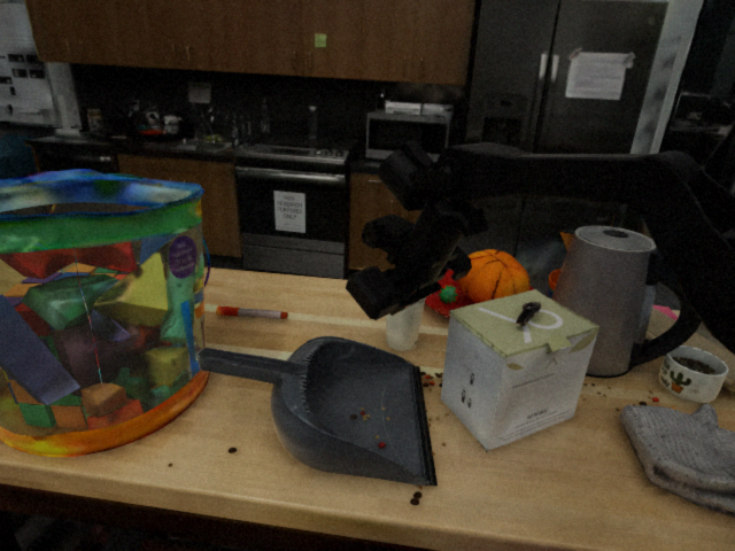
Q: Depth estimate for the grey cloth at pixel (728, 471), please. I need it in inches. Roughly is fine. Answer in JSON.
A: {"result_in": 21}
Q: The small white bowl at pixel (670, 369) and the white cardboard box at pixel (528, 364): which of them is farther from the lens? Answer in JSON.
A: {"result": "small white bowl"}
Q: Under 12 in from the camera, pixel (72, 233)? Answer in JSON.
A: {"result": false}
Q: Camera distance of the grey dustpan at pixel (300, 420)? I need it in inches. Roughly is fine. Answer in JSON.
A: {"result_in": 21}
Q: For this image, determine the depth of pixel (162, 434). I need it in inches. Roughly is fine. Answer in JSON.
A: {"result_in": 24}
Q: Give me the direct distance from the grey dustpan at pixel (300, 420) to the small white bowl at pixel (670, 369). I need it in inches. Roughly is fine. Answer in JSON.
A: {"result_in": 22}
